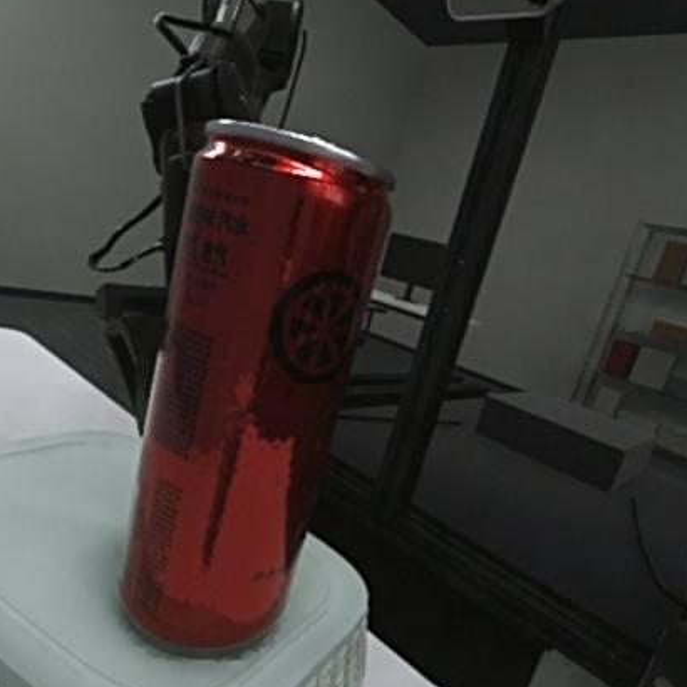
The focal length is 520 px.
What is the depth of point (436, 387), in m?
0.491
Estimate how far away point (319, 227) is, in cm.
12.5
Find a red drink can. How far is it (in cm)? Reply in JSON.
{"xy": [201, 518], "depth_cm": 14.1}
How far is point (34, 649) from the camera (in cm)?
14.5
